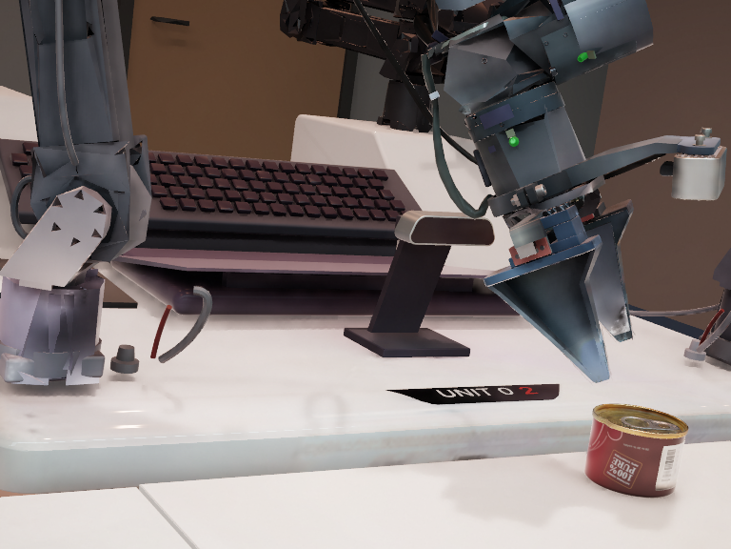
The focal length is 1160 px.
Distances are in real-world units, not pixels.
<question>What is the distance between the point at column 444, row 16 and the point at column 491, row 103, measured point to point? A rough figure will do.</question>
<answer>0.78 meters.</answer>
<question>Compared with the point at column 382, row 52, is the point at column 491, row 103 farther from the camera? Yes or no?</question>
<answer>No.</answer>
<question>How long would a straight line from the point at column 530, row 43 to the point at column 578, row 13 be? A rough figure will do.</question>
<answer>0.03 meters.</answer>
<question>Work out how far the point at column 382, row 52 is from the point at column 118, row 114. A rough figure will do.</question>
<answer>0.87 meters.</answer>
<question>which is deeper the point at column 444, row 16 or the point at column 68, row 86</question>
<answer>The point at column 444, row 16.</answer>
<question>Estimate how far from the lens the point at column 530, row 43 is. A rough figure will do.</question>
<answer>0.63 meters.</answer>
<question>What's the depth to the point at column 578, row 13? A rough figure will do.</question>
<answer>0.63 meters.</answer>
